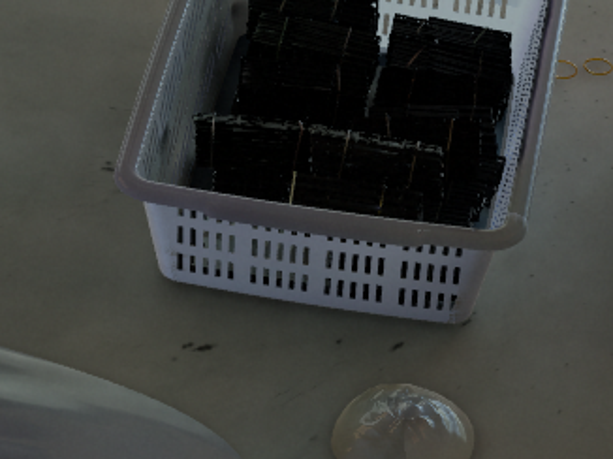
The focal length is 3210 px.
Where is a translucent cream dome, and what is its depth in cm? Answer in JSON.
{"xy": [418, 439], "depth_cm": 279.6}
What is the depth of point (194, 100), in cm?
313.1
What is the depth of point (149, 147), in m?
2.951
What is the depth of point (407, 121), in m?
3.039
